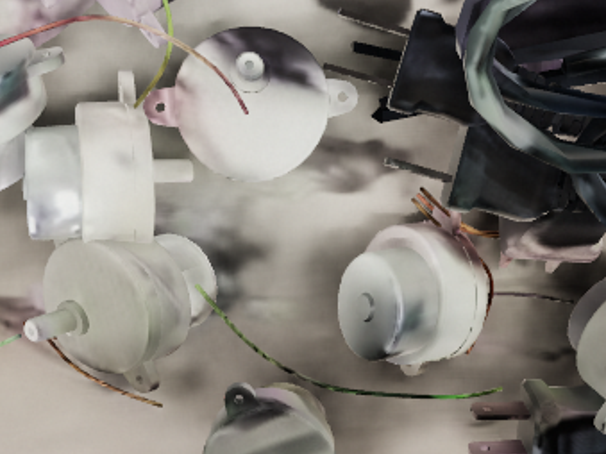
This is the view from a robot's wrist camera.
Estimate how far point [419, 349] lies from point [6, 353] in the physical scene.
A. 6.9 centimetres
B. 11.2 centimetres
Answer: B
Estimate how far point [220, 50] lies from point [345, 24] in the physical scene.
A. 1.8 centimetres
B. 3.9 centimetres
C. 0.8 centimetres
D. 8.6 centimetres
Answer: B
Estimate how far point [211, 90] lies from point [428, 445] in the physical scene.
A. 18.1 centimetres
B. 27.0 centimetres
C. 8.1 centimetres
D. 12.1 centimetres
Answer: D
